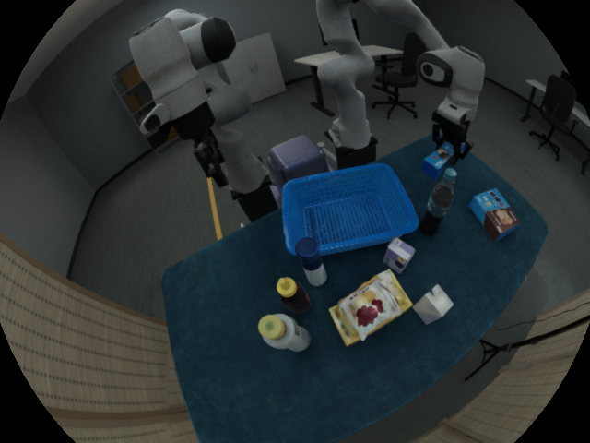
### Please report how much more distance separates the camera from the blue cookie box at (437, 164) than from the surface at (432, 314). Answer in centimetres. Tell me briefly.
11.0 centimetres farther.

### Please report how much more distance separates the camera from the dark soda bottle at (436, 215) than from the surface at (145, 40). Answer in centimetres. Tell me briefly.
30.0 centimetres farther.

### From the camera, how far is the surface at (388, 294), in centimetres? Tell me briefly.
It's about 38.5 centimetres away.

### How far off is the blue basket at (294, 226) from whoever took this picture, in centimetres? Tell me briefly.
The camera is 61.4 centimetres from the blue basket at (294, 226).

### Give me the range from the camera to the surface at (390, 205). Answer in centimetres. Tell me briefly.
The depth is 61.6 centimetres.

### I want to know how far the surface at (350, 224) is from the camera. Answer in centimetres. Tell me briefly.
It's about 64.5 centimetres away.

